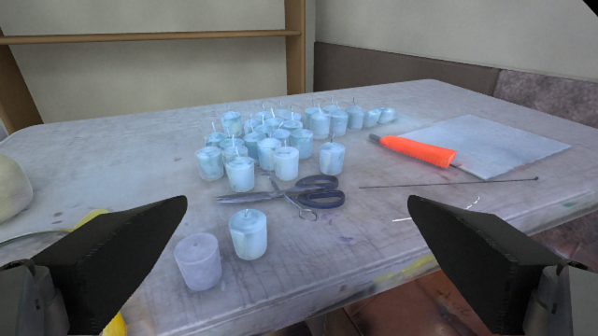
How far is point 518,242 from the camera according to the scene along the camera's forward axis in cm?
7.1

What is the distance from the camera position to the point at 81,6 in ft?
4.571

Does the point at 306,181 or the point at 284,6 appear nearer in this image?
the point at 306,181

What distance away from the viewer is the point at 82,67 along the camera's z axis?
4.920ft

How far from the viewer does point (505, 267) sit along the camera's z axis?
0.213ft

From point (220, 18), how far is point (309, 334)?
1672mm

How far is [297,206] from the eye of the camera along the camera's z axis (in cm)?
36.0

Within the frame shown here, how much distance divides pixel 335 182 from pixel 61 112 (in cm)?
181.2

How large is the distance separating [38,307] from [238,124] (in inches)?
20.21

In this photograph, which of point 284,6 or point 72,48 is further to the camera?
point 284,6

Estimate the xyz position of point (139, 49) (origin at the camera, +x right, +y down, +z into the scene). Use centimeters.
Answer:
(-87.7, -65.0, 155.4)

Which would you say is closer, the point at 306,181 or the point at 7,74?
the point at 306,181

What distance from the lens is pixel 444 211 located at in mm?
92

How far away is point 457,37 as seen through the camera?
0.892 meters

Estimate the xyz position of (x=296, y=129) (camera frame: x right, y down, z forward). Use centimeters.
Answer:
(-0.4, -6.8, 49.3)

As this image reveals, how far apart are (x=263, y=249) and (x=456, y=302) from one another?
2.112 feet

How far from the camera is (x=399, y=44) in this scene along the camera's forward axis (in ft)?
3.729
